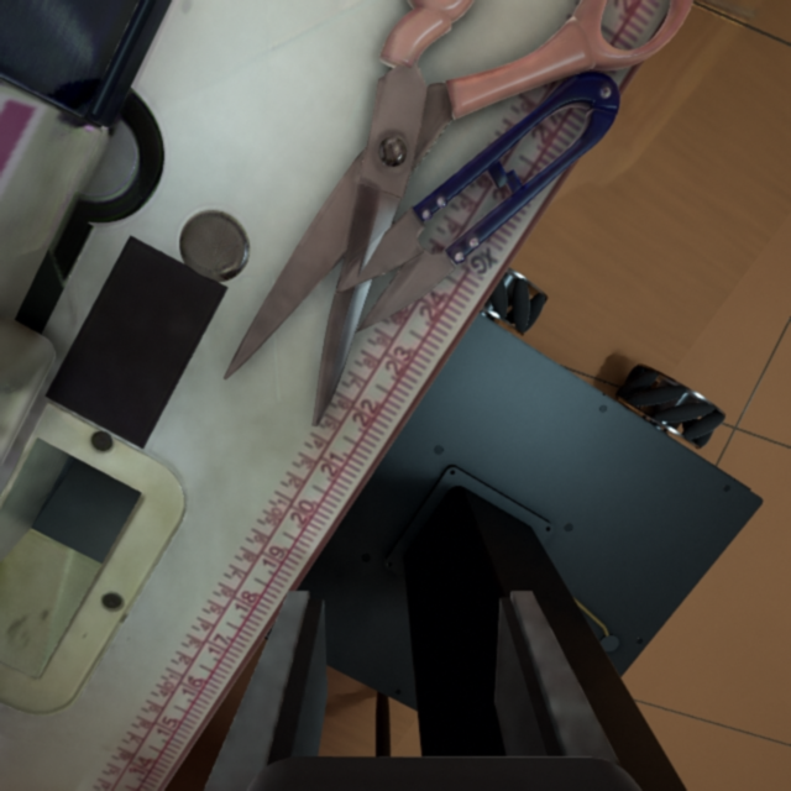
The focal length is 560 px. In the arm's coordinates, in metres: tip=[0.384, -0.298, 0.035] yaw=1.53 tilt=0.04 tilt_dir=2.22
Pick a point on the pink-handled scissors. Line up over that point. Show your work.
Pink-handled scissors: at (408, 121)
Where the gripper would land: (392, 442)
Offset right in the picture ≈ 0.005 m
Offset up in the picture ≈ 0.123 m
Picture right, in the arm's axes = (cos(yaw), sin(yaw)) = (cos(1.53), sin(1.53)) = (0.041, 0.999)
Picture up, in the arm's axes = (-sin(yaw), cos(yaw)) = (-0.999, 0.041)
Move = offset right × picture right + offset up × picture up = 0.005 × (0.041, 0.999) + 0.123 × (-0.999, 0.041) = (-0.123, 0.010) m
Target = tip + move = (0.384, -0.298) + (-0.123, 0.010) = (0.261, -0.288) m
Length of the move = √((-0.123)² + 0.010²) = 0.123 m
Lined up before the move (within 0.02 m)? 0.123 ≥ 0.02, so no
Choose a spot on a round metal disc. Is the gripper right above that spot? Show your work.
Round metal disc: at (209, 251)
Where the gripper would land: (392, 442)
Offset right in the picture ≈ -0.069 m
Offset up in the picture ≈ 0.079 m
Picture right, in the arm's axes = (cos(yaw), sin(yaw)) = (cos(1.53), sin(1.53)) = (0.041, 0.999)
Picture up, in the arm's axes = (-sin(yaw), cos(yaw)) = (-0.999, 0.041)
Move = offset right × picture right + offset up × picture up = -0.069 × (0.041, 0.999) + 0.079 × (-0.999, 0.041) = (-0.082, -0.066) m
Target = tip + move = (0.384, -0.298) + (-0.082, -0.066) = (0.302, -0.364) m
Length of the move = √((-0.082)² + (-0.066)²) = 0.105 m
Lined up (within 0.02 m)? 0.105 ≥ 0.02, so no
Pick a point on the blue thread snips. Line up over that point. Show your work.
Blue thread snips: at (606, 106)
Where the gripper would land: (392, 442)
Offset right in the picture ≈ 0.074 m
Offset up in the picture ≈ 0.128 m
Picture right, in the arm's axes = (cos(yaw), sin(yaw)) = (cos(1.53), sin(1.53)) = (0.041, 0.999)
Picture up, in the arm's axes = (-sin(yaw), cos(yaw)) = (-0.999, 0.041)
Move = offset right × picture right + offset up × picture up = 0.074 × (0.041, 0.999) + 0.128 × (-0.999, 0.041) = (-0.125, 0.079) m
Target = tip + move = (0.384, -0.298) + (-0.125, 0.079) = (0.259, -0.219) m
Length of the move = √((-0.125)² + 0.079²) = 0.148 m
Lined up before the move (within 0.02 m)? 0.148 ≥ 0.02, so no
